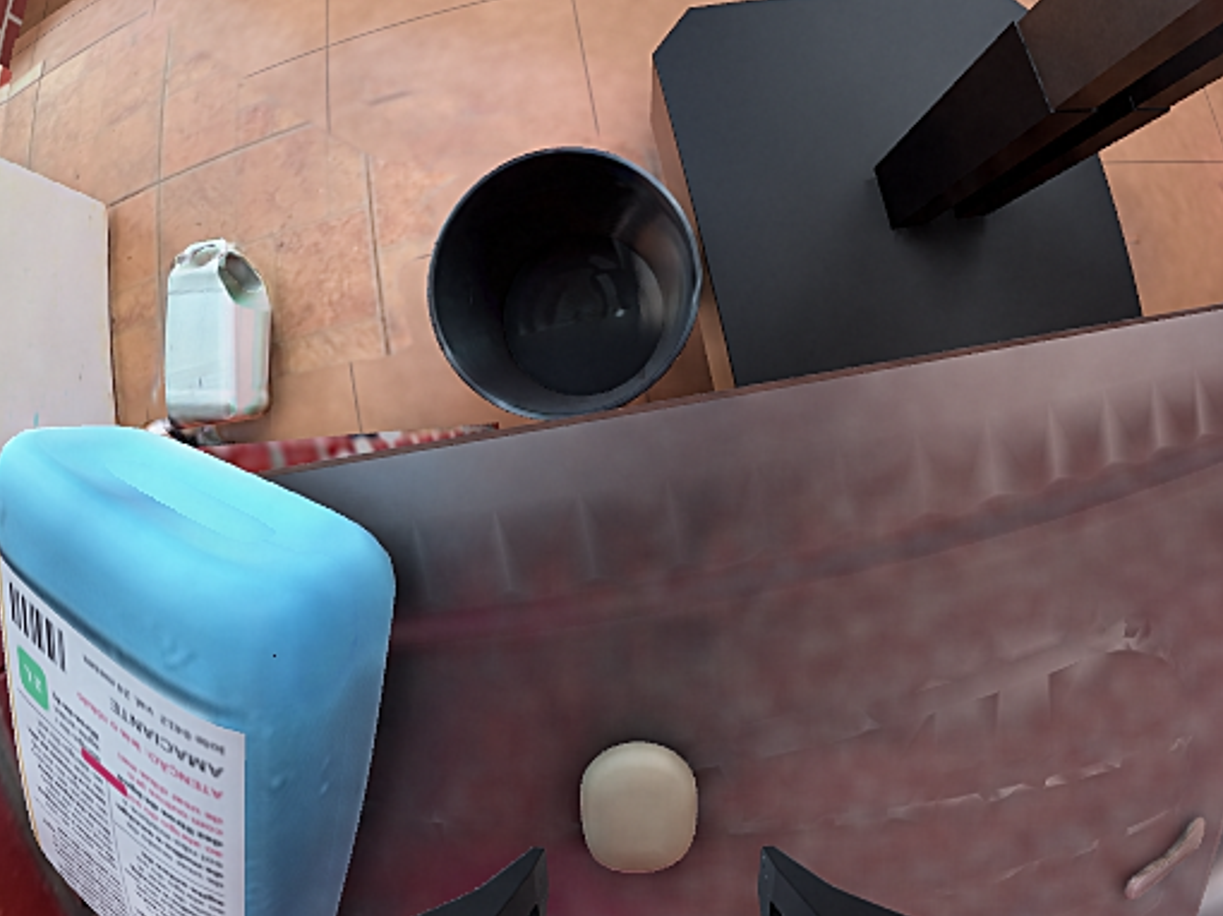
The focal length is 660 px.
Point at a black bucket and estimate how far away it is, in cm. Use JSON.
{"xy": [533, 264], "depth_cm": 97.0}
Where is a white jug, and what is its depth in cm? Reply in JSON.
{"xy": [229, 298], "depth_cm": 85.2}
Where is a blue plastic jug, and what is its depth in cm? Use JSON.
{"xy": [125, 552], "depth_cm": 8.7}
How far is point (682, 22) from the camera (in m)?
0.738
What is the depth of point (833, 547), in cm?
14.8
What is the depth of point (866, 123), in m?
0.738
